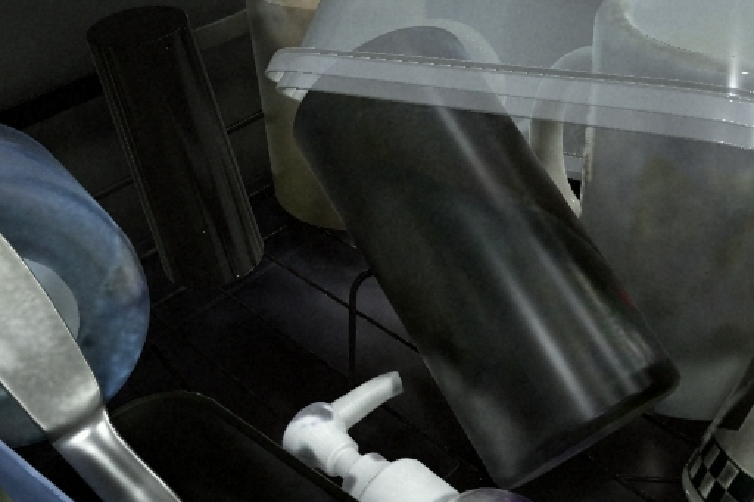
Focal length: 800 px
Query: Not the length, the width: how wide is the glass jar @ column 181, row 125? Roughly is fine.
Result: Just about 4 cm.
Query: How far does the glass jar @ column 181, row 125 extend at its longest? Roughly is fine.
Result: I make the glass jar @ column 181, row 125 about 11 cm.
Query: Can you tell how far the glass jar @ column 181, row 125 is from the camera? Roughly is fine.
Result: About 29 cm from the camera.
